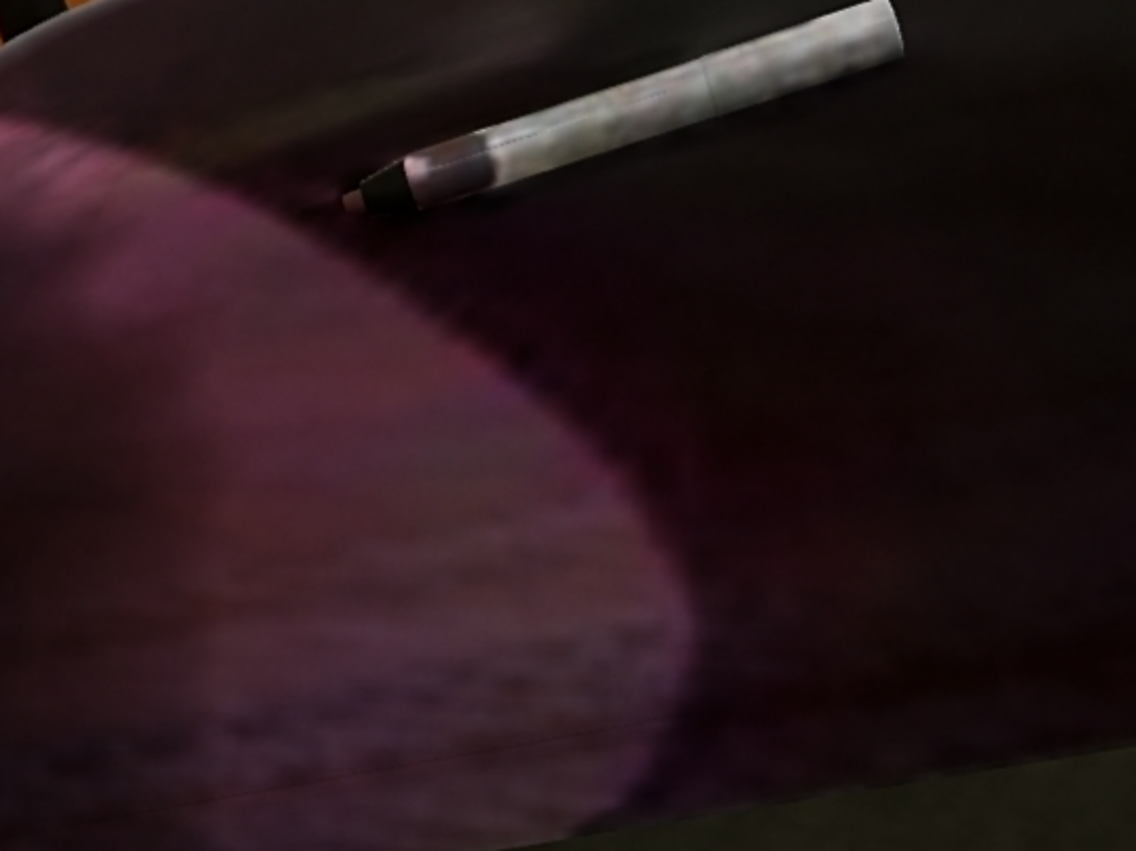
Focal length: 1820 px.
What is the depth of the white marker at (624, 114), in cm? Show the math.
Physical size: about 13.3 cm
Edge pixels: (345, 206), (896, 25)
Size in the image = sqrt((896 - 345)^2 + (206 - 25)^2) = 580 px
Distance = focal length * physical size / size in the image = 1820 * 13.3 / 580 = 41.7 cm
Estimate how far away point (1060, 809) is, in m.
0.82
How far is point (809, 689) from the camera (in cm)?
29.7
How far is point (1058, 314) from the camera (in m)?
0.32
